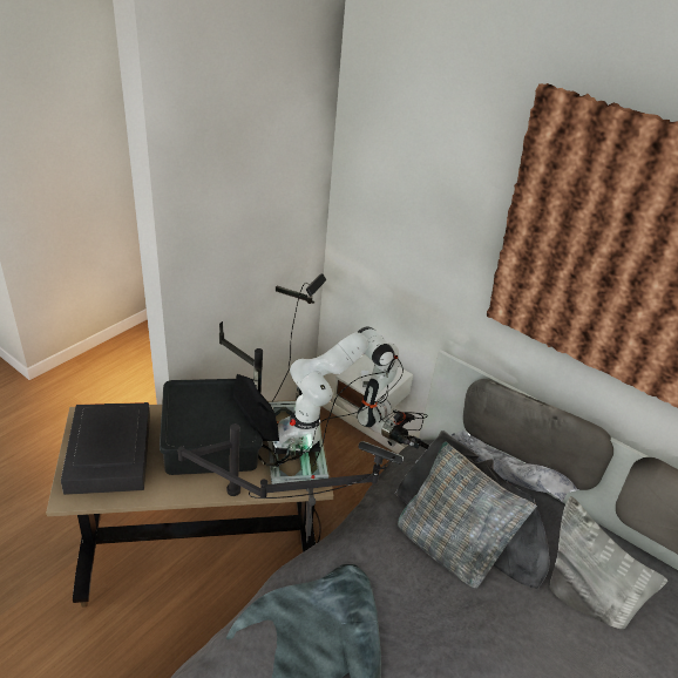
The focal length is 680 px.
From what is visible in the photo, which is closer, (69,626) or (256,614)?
(256,614)

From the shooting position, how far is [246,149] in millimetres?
2944

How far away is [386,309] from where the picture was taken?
3.70 m

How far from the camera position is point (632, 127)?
8.071 ft

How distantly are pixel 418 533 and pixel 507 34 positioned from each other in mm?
2116

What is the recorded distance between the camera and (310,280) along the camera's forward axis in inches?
150.29

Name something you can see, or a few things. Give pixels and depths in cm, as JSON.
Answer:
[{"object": "grey headboard cushion", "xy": [581, 452], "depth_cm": 306.3}, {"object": "teal blanket", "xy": [319, 656], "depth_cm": 260.2}]

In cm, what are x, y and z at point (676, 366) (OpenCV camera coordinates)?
(137.4, 11.2, 276.4)

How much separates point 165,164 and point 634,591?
8.336ft

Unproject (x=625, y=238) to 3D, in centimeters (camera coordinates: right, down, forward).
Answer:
(112.6, -39.4, 266.1)

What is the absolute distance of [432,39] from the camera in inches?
111.44

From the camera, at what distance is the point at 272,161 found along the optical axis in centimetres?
311.1

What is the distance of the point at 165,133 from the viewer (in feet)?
8.40

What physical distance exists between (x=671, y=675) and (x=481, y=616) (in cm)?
75.9

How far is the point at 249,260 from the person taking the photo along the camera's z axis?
330.4 centimetres

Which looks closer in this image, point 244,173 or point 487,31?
point 487,31

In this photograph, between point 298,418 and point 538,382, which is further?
point 538,382

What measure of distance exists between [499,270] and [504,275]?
0.03 m
